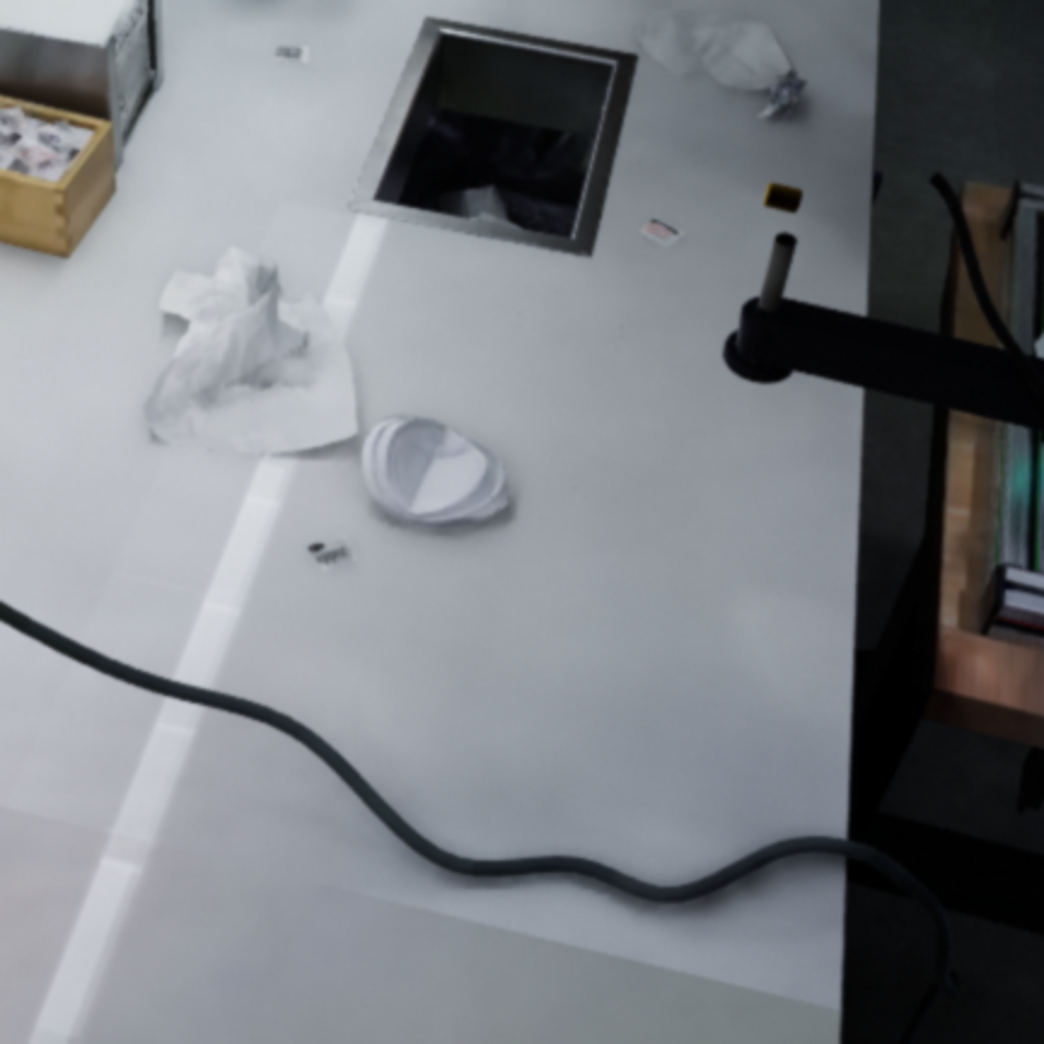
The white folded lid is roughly 9 cm across.
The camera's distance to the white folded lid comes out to 107 cm.
